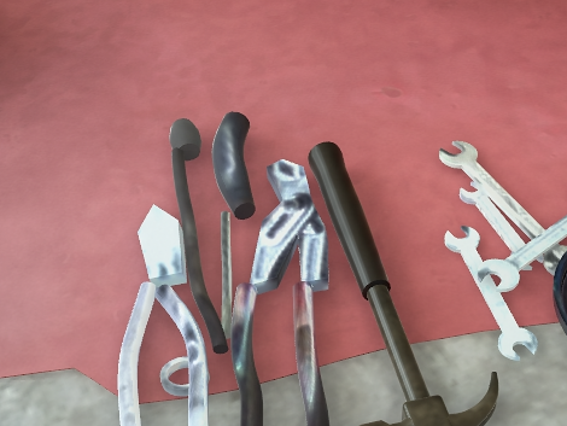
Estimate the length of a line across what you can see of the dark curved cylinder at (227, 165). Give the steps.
Real span ~ 2.3 cm
Endpoints: (213, 167), (244, 164)
Apparent span = sqrt((244 - 213)**2 + (167 - 164)**2) = 31 px
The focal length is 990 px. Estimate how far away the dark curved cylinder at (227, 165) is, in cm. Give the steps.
Depth = focal length * real span / apparent span = 990 * 2.3 / 31 = 73.5 cm
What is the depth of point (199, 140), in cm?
75.7
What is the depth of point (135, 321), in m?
0.633
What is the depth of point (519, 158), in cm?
72.9
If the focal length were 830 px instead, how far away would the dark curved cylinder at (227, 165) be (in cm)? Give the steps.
Depth = focal length * real span / apparent span = 830 * 2.3 / 31 = 61.6 cm
